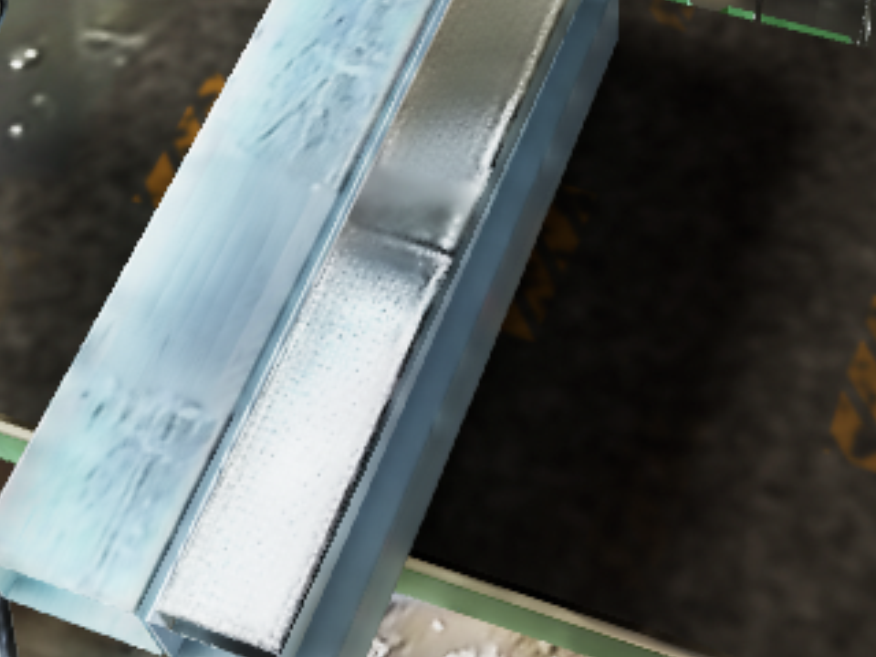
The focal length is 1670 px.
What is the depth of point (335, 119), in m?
0.75
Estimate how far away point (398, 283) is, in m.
0.68
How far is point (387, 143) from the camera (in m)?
0.72
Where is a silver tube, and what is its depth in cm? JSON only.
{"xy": [302, 529], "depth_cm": 62.8}
